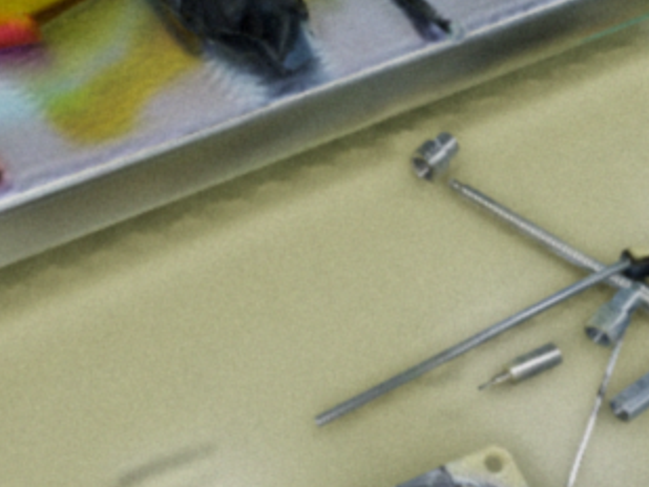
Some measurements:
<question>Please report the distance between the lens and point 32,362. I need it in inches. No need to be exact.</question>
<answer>The depth is 11 inches.</answer>
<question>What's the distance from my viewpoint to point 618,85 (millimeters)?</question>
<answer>It's about 305 millimeters away.</answer>
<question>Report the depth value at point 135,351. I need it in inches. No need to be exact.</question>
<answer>It's about 10 inches away.</answer>
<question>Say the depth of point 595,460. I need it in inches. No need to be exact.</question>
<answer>Looks like 7 inches.</answer>
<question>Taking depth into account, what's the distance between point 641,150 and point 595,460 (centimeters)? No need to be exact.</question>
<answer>It comes to 20 centimeters.</answer>
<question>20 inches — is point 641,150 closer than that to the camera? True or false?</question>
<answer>True.</answer>
